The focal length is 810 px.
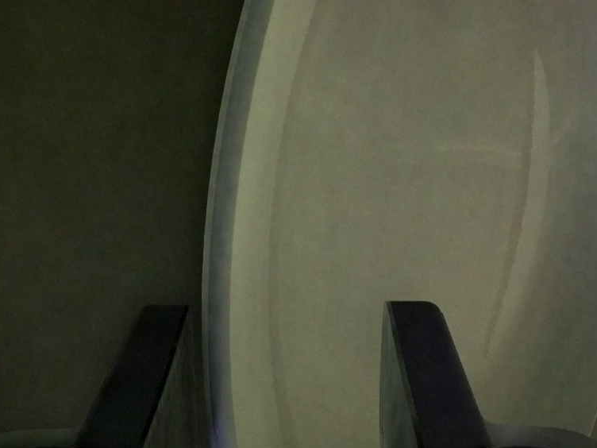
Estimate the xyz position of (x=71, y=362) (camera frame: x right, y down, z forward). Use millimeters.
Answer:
(-31, 19, 112)

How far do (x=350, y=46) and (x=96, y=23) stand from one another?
0.152ft

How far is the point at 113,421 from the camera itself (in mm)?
74

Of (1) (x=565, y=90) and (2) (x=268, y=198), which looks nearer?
(2) (x=268, y=198)

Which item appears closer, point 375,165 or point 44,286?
point 44,286

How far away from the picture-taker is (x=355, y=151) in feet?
0.467

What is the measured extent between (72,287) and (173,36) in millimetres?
39

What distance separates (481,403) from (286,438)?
8.9cm

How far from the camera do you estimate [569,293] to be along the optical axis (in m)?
0.239

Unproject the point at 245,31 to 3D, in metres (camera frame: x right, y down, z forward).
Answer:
(-0.006, -0.022, 0.093)

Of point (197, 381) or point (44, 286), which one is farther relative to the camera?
point (197, 381)

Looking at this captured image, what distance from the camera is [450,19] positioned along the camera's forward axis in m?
0.162

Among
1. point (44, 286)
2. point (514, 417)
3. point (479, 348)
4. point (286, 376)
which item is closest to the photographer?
point (44, 286)

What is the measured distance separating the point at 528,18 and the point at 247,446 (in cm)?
13.1

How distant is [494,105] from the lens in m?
0.182

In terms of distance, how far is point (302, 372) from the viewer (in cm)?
13.8

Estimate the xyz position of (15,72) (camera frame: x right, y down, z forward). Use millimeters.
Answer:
(-34, -18, 98)

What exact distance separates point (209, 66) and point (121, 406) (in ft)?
0.208

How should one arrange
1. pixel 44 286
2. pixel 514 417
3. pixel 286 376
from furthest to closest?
1. pixel 514 417
2. pixel 286 376
3. pixel 44 286

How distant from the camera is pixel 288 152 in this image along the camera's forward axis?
12.4cm

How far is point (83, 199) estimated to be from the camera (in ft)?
0.358

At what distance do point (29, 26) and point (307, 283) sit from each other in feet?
0.201

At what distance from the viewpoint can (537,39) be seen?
201 mm
